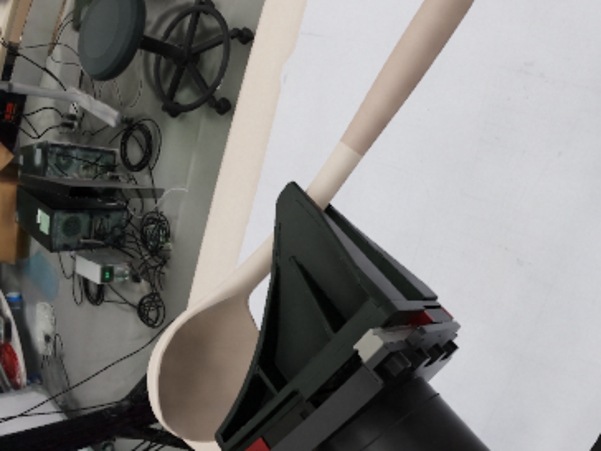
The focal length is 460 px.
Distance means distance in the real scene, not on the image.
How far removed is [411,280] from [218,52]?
4.817 feet

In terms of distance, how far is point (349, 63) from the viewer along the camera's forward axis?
1.698 ft

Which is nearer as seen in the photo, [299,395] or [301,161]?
[299,395]

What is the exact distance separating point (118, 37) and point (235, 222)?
2.534 ft

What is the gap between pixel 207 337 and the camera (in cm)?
25.2

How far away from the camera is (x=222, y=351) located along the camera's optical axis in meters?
0.259

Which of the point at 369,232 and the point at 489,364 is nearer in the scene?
the point at 489,364

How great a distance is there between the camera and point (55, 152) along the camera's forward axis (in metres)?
1.562

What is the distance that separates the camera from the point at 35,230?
5.183ft

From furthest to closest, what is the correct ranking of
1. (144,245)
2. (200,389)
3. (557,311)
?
(144,245), (557,311), (200,389)

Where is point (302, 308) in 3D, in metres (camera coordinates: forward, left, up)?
(0.193, -0.001, -0.035)

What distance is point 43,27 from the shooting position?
158.2cm

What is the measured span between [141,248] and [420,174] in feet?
4.902

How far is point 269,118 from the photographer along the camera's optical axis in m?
0.611

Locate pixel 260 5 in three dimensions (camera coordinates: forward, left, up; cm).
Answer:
(138.1, 13.0, 71.5)

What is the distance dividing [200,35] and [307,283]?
1.563 metres

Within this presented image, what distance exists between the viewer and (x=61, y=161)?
159.3 cm

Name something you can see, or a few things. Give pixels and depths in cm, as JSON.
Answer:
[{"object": "black stool", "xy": [116, 4], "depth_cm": 109.9}]
